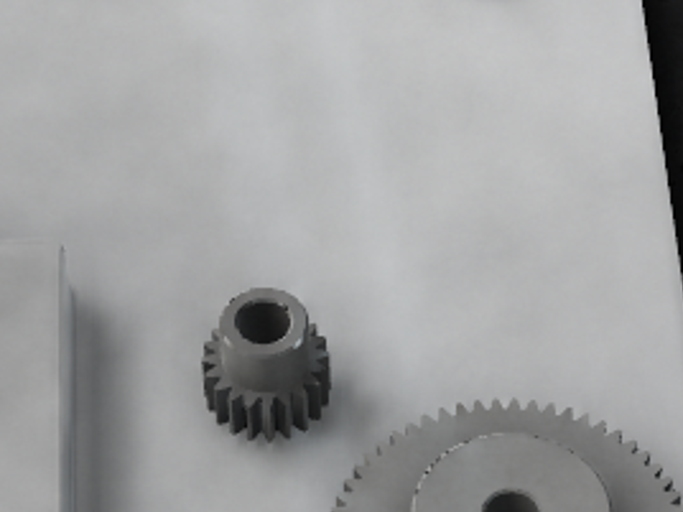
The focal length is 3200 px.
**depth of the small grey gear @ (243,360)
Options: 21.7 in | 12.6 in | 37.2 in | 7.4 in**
21.7 in

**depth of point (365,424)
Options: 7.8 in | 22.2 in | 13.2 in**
22.2 in

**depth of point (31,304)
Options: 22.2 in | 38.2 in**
22.2 in

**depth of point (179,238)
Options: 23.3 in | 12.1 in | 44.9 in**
23.3 in

